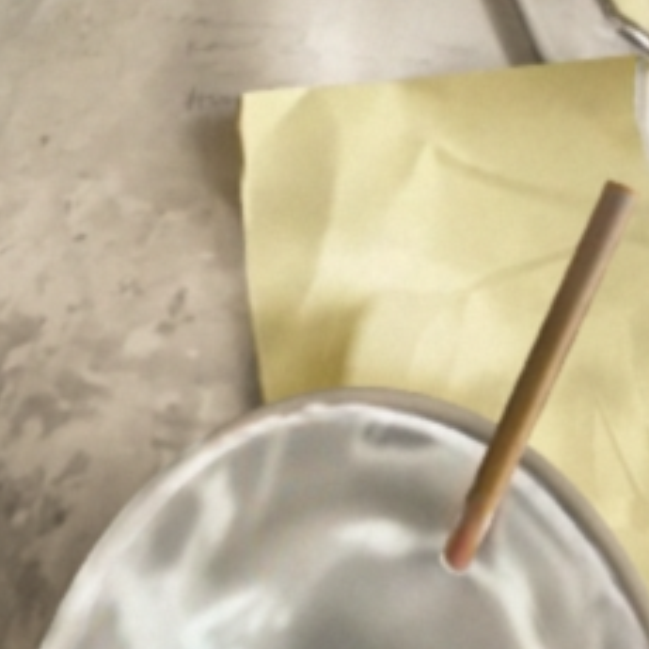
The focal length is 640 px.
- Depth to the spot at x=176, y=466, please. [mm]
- 91 millimetres.
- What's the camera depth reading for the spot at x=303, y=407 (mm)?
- 92 millimetres.
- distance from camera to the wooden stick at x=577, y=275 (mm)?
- 65 millimetres.
